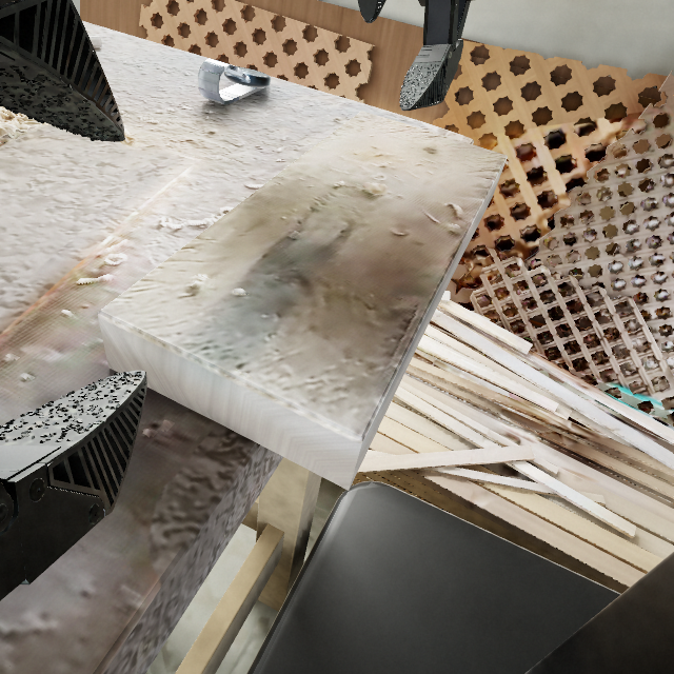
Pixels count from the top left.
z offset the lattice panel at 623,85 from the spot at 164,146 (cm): 76.4
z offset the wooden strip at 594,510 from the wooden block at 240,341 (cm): 79.3
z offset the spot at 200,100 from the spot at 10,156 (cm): 11.9
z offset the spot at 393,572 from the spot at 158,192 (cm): 42.4
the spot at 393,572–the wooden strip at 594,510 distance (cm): 46.3
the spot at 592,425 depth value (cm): 112.8
